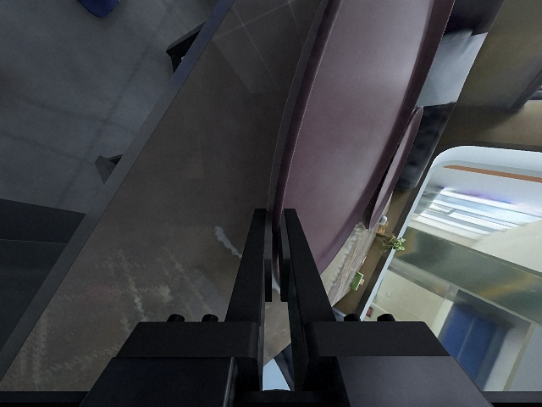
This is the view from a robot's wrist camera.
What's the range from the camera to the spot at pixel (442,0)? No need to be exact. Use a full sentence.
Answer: The spot at pixel (442,0) appears at a camera distance of 17 centimetres.
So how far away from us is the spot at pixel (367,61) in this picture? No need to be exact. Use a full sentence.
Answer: Seen from the camera, the spot at pixel (367,61) lies at a depth of 11 centimetres.
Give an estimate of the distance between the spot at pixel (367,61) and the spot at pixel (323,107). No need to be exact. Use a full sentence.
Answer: The vector from the spot at pixel (367,61) to the spot at pixel (323,107) has a length of 6 centimetres.
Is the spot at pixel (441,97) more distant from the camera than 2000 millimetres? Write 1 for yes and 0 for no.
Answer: 0
